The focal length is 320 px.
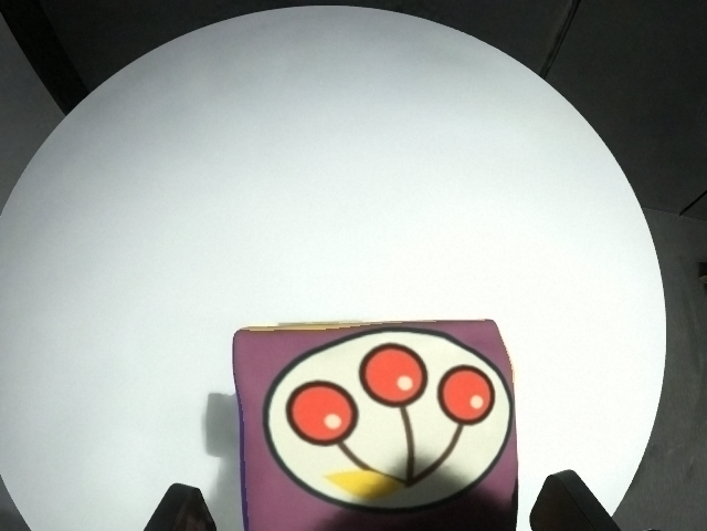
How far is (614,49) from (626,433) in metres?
0.978

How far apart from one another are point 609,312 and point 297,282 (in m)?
0.304

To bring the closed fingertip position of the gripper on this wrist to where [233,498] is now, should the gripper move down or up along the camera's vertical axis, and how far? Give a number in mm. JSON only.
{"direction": "down", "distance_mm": 115}

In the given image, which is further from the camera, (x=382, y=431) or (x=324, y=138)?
(x=324, y=138)

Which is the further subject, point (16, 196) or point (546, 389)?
point (16, 196)

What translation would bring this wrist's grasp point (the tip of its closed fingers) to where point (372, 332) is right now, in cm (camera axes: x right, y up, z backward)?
(-0.2, 4.2, -0.9)

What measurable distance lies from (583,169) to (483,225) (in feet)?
0.654

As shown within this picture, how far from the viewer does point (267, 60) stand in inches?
15.66

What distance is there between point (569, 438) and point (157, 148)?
1.744 feet

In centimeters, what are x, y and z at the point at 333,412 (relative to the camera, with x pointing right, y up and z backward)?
(-0.5, -3.5, -7.0)

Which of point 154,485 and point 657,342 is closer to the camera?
point 154,485

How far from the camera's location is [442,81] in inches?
14.85

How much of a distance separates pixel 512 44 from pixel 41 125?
4.411 ft

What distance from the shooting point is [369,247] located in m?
0.268

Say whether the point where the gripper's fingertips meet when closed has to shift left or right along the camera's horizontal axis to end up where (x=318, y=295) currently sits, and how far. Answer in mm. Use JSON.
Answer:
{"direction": "left", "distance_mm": 34}

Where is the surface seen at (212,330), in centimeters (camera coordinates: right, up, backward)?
(-11.4, -5.2, -23.5)

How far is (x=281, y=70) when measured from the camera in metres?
0.384

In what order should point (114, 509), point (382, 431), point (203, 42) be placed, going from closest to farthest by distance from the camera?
point (382, 431) < point (114, 509) < point (203, 42)

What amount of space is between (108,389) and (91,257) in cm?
14.6

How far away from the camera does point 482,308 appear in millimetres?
246

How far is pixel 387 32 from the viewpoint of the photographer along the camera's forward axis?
441 mm

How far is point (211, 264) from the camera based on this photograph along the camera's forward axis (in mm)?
259

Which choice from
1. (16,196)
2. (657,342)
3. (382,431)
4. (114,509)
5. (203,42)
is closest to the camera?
(382,431)

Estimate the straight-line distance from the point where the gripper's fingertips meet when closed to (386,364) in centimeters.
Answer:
3.5

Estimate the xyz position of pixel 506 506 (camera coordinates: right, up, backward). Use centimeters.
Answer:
(4.1, -6.5, -6.1)

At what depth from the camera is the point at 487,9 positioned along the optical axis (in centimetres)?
53.7

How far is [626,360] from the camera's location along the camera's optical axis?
8.76 inches
